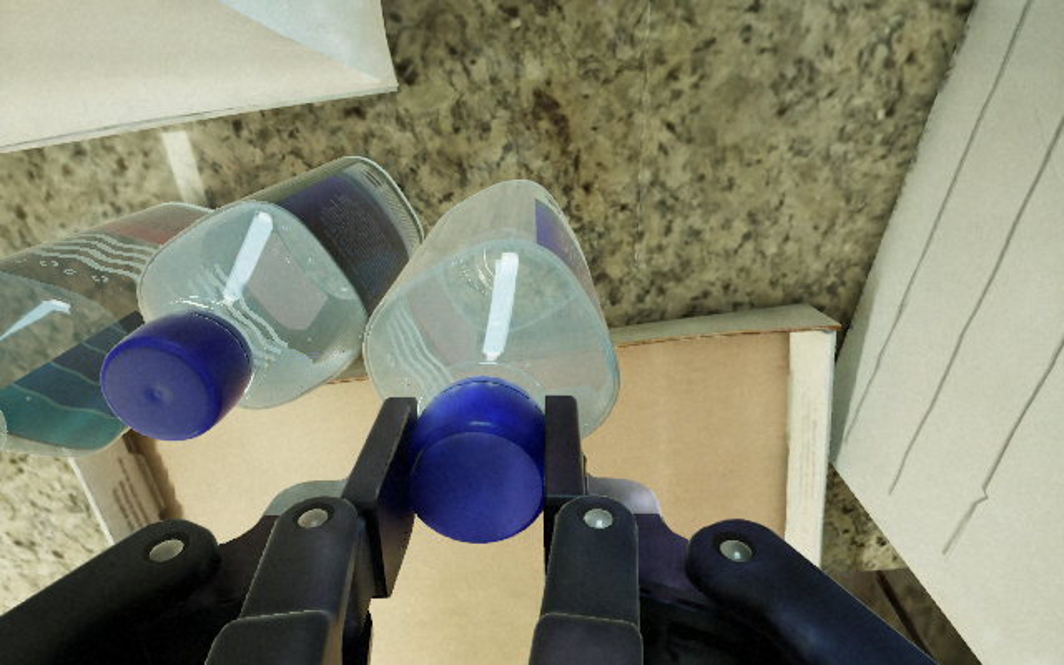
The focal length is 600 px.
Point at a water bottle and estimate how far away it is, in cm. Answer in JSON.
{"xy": [496, 298], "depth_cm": 14.6}
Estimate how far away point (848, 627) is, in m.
0.070
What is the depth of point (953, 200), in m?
0.268
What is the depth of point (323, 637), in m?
0.066
